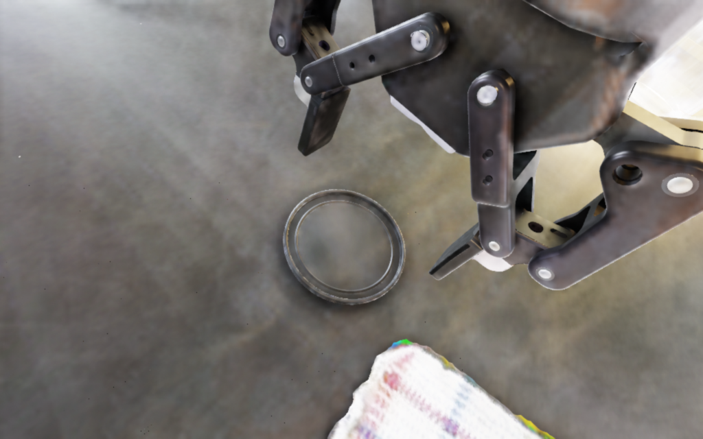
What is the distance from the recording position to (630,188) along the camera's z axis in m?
0.088

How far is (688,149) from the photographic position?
0.267 feet

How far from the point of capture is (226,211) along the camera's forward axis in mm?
212

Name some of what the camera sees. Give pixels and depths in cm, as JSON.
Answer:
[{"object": "black round lid", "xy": [344, 256], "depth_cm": 21.7}]

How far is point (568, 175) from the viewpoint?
1.107ft

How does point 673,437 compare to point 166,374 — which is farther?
point 673,437

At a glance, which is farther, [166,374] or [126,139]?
[126,139]

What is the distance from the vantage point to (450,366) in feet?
0.658

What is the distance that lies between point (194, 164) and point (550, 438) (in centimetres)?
27.3

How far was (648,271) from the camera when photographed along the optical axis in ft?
0.979

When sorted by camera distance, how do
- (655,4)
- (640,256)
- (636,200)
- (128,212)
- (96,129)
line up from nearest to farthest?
(655,4) < (636,200) < (128,212) < (96,129) < (640,256)

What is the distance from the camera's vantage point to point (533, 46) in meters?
0.087

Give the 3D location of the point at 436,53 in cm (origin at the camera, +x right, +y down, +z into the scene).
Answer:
(2.4, -4.8, 9.8)

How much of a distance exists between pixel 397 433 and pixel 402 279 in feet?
0.284

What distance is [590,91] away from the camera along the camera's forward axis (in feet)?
0.278

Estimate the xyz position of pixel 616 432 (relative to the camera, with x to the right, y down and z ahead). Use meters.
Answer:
(0.166, 0.133, 0.212)

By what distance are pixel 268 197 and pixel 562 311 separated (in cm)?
22.7

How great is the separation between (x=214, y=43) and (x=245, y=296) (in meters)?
0.223
